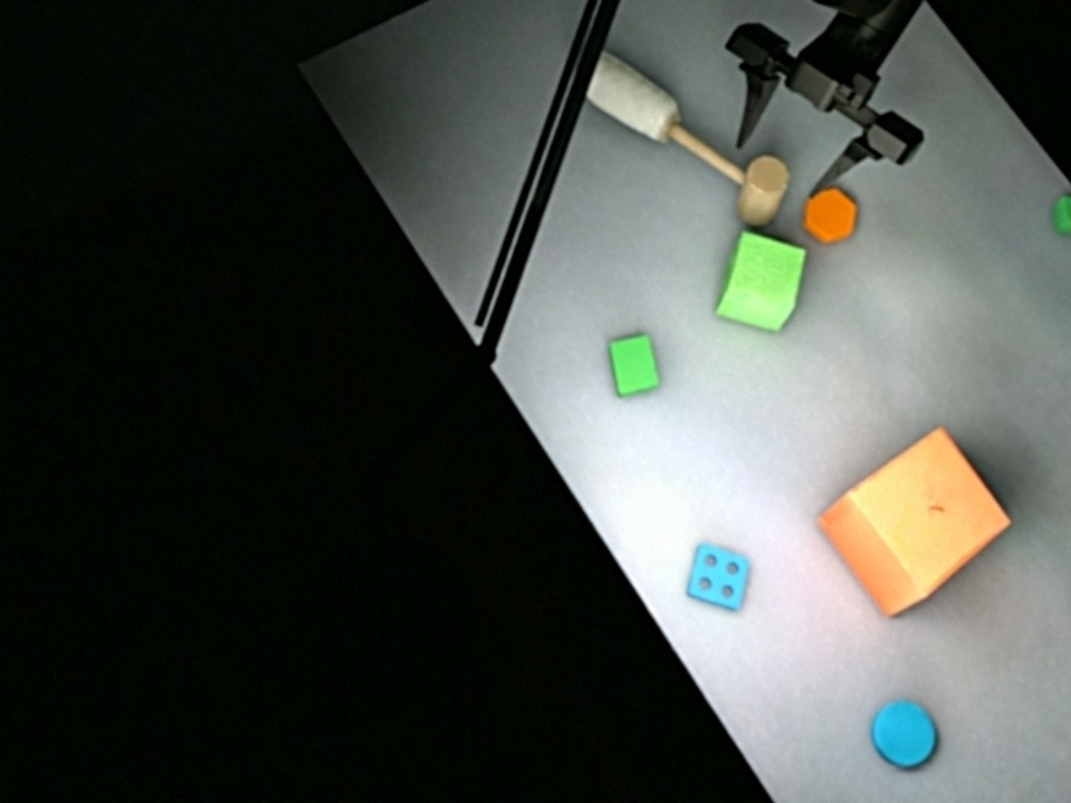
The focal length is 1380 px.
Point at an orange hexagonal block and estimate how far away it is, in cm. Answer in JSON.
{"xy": [839, 210], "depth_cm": 131.2}
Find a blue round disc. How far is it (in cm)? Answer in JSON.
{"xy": [902, 739], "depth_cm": 113.2}
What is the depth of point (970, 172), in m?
1.368
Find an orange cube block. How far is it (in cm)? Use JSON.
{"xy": [920, 554], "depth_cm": 110.7}
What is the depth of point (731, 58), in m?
1.376
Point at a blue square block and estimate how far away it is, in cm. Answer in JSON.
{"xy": [719, 579], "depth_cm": 116.4}
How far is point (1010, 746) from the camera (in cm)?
115.8
